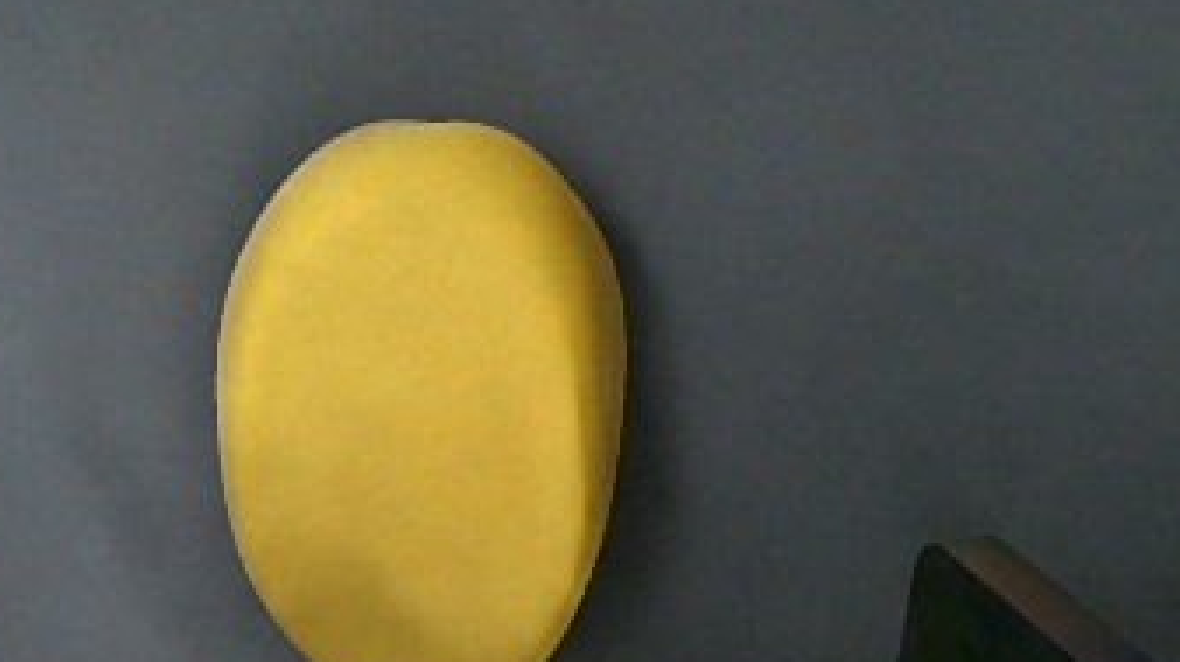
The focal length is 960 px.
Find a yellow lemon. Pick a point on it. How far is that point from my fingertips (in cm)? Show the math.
Where the fingertips would meet: at (417, 617), depth ≈ 7.4 cm
Yellow lemon: at (432, 495), depth ≈ 11.1 cm
Ahead = object depth - fingertip depth = 11.1 - 7.4 = 3.7 cm
Right of the fingertips ≈ 0.1 cm
Down from the fingertips ≈ 0.1 cm
Straight-line distance = √(ahead² + right² + down²) = √(3.7² + 0.1² + 0.1²) = 3.7 cm
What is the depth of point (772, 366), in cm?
15.0
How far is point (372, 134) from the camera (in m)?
0.13
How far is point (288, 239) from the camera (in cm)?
11.7
